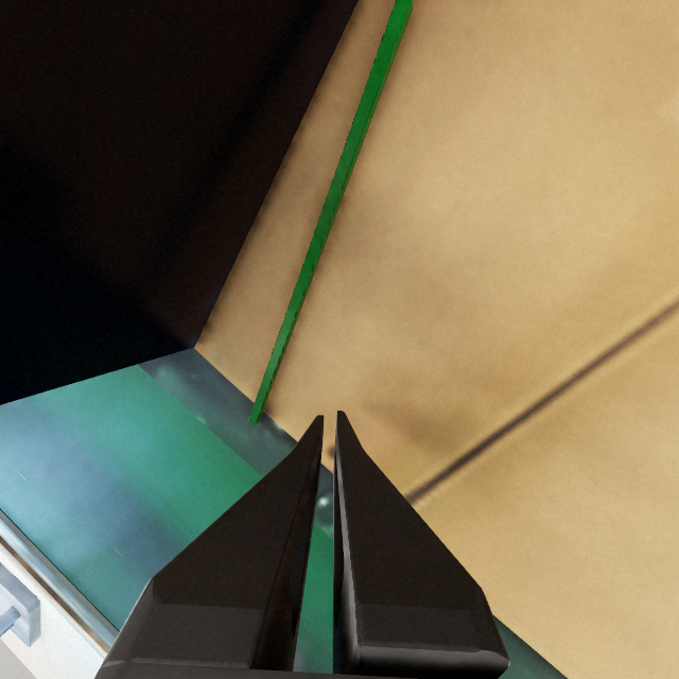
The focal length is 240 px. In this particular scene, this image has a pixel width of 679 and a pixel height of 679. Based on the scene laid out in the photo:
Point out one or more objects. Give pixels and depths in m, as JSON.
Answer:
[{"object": "green thin stick", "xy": [344, 168], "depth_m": 0.098}]

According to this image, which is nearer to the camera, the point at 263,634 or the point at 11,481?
the point at 263,634

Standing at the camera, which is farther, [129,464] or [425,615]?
[129,464]

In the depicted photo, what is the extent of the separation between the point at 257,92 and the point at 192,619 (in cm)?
12.7

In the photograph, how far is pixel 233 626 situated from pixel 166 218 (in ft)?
0.338

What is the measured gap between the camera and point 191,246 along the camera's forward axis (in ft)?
0.317

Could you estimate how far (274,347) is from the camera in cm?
12.9

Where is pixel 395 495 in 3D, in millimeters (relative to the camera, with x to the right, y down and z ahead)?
(12, 35, 53)

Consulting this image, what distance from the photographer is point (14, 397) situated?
0.079 meters

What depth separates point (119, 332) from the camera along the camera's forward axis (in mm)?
96

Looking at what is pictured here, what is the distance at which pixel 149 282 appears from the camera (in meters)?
0.092

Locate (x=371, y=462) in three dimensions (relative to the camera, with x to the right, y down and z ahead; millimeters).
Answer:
(9, 34, 66)

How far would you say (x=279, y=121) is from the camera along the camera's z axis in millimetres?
91

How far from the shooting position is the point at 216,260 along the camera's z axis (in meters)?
0.113

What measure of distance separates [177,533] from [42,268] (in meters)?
0.254

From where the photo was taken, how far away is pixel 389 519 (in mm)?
47

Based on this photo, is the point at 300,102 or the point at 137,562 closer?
the point at 300,102

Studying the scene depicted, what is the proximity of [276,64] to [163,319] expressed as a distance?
10.6 centimetres
